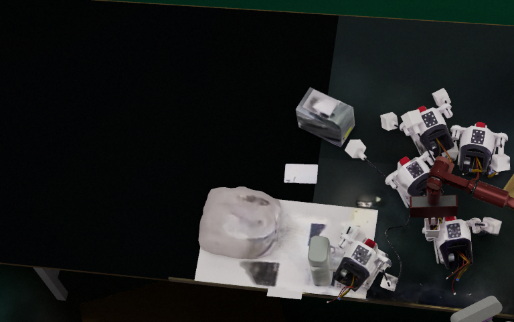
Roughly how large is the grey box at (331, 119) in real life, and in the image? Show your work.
Real size ≈ 23.7 cm
Opposite edges: (298, 104), (351, 129)
Size in the image = √((351 − 298)² + (129 − 104)²) = 59 px
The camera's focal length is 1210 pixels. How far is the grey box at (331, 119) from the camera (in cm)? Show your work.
Distance = focal length × real size / size in the image = 1210 × 23.7 / 59 = 486.1 cm
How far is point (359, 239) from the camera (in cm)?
452.6
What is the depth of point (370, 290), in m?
4.432
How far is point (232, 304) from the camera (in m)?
5.095
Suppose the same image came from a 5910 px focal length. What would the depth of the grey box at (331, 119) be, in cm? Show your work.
Distance = focal length × real size / size in the image = 5910 × 23.7 / 59 = 2374.0 cm
